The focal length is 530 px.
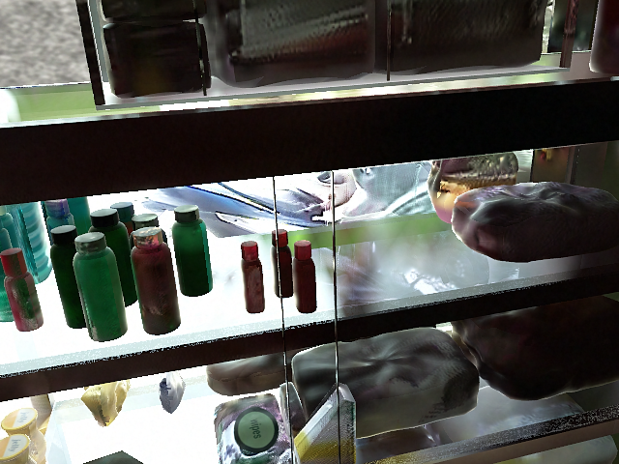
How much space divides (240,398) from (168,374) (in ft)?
0.349

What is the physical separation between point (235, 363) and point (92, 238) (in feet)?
1.170

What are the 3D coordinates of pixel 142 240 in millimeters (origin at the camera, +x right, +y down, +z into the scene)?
(-154, 8, 487)

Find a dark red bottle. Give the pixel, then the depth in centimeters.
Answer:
[250,272], 53.2 centimeters

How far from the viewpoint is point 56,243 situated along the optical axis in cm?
50.7

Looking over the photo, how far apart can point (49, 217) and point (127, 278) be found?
111 mm

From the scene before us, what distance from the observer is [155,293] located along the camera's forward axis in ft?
1.645

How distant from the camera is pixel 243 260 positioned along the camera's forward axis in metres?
0.542

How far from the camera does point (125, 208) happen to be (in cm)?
58.3

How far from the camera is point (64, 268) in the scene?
0.510 meters

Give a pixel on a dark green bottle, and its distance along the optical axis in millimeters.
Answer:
(192, 245), 568 millimeters

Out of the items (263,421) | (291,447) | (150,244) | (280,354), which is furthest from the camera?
(280,354)

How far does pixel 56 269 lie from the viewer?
0.513 m

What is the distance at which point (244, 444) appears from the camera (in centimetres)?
63.7

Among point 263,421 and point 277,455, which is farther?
point 263,421

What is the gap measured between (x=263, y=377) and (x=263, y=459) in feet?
0.506

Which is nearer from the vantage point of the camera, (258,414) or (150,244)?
(150,244)

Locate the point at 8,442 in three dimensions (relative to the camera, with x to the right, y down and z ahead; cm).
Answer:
(-34.1, 23.8, 59.6)

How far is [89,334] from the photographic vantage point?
1.689ft
